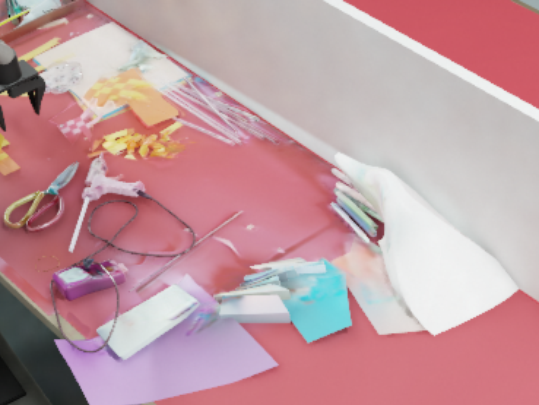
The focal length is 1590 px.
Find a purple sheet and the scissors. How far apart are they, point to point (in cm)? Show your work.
Purple sheet: pixel (196, 350), depth ≈ 257.7 cm
Scissors: pixel (67, 171), depth ≈ 297.3 cm
Offset across the image ≈ 42.2 cm
Depth offset = 297.3 - 257.7 = 39.6 cm
Distance = √(offset across the image² + depth offset²) = √(42.2² + 39.6²) = 57.9 cm
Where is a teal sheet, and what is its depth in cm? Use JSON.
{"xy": [317, 306], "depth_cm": 259.9}
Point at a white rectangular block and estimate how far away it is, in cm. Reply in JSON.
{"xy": [157, 320], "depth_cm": 262.0}
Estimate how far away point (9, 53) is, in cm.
288.5
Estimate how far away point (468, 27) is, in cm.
315.7
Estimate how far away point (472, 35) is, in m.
3.13
